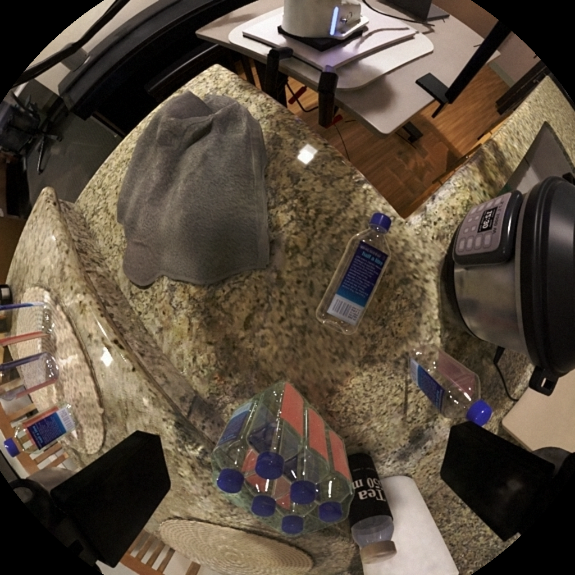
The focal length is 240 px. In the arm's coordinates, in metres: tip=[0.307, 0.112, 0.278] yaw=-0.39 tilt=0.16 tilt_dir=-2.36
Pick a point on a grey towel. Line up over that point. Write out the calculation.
Grey towel: pixel (200, 152)
Going straight down, the gripper lands at: (303, 313)
Offset right in the image ~ -0.160 m
Offset up in the image ~ 0.258 m
Image right, in the arm's axes = (cos(yaw), sin(yaw)) = (cos(-0.39), sin(-0.39)) = (0.925, -0.380)
Image up, in the arm's axes = (-sin(yaw), cos(yaw)) = (0.380, 0.925)
Move = offset right * image right + offset up * image up = -0.160 * (0.925, -0.380) + 0.258 * (0.380, 0.925) = (-0.050, 0.299) m
Target = tip + move = (0.307, 0.112) + (-0.050, 0.299) = (0.257, 0.411) m
Length of the move = sqrt((-0.050)**2 + 0.299**2) = 0.303 m
Lined up already (within 0.02 m)? 0.303 >= 0.02, so no
